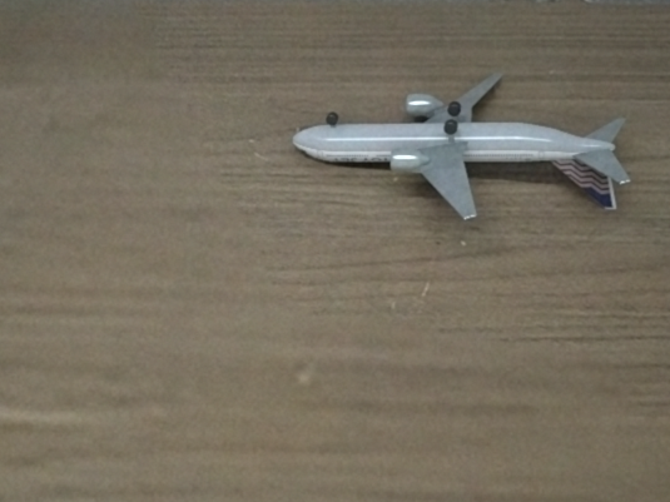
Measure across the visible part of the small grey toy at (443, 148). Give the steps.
True span ≈ 13.0 cm
Endpoints: (316, 157), (614, 137)
Apparent span = √((614 − 316)² + (157 − 137)²) = 299 px
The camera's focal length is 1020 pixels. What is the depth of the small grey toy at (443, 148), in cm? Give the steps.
Distance from the camera = focal length × true span / apparent span = 1020 × 13.0 / 299 = 44.3 cm
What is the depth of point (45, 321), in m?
0.43
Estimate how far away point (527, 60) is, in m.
0.50
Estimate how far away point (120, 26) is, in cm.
51.5
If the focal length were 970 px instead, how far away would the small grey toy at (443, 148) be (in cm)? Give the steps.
Distance from the camera = focal length × true span / apparent span = 970 × 13.0 / 299 = 42.2 cm
